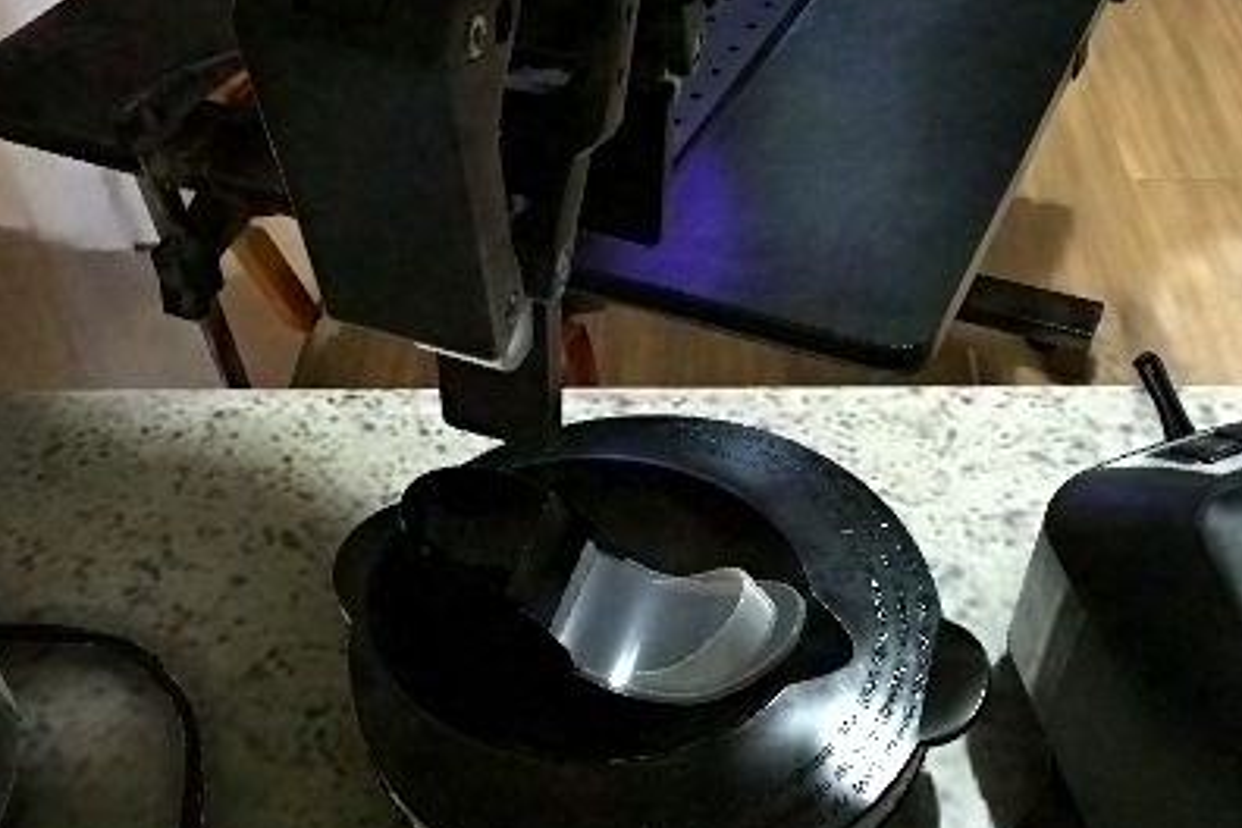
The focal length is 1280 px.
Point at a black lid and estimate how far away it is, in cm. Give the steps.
Position in the image: (726, 584)
Endpoints: (375, 771), (927, 570)
Size in the image = sqrt((927 - 375)**2 + (771 - 570)**2) = 587 px
True size ~ 14.7 cm
Depth = focal length * true size / size in the image = 1280 * 14.7 / 587 = 32.1 cm
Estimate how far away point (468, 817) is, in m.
0.29
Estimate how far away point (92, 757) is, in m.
0.35
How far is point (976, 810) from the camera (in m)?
0.33
